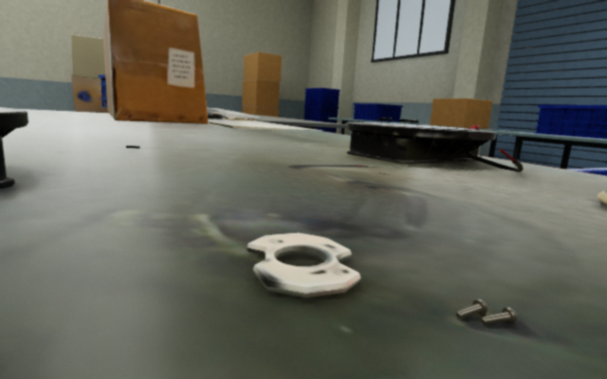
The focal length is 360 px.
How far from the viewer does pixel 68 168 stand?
0.963 ft

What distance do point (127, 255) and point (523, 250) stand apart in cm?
16.8

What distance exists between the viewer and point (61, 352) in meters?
0.081

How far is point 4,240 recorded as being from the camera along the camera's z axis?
0.463 ft

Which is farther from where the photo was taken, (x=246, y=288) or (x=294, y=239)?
(x=294, y=239)

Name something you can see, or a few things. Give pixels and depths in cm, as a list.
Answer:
- carton [146, 80]: 105.0 cm

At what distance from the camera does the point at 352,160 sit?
453mm

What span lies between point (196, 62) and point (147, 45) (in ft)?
0.473

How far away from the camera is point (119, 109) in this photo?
1.031 metres

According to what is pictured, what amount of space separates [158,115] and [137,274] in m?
1.070

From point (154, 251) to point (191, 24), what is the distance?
1123 mm

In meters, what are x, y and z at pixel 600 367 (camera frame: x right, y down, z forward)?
(0.071, 0.043, 0.087)

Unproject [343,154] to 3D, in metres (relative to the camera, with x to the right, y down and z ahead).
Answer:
(0.057, -0.049, 0.512)

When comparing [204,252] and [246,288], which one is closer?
[246,288]

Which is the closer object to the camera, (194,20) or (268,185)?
(268,185)

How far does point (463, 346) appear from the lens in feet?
0.301

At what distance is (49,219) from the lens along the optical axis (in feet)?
0.552

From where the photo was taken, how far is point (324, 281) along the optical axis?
113mm
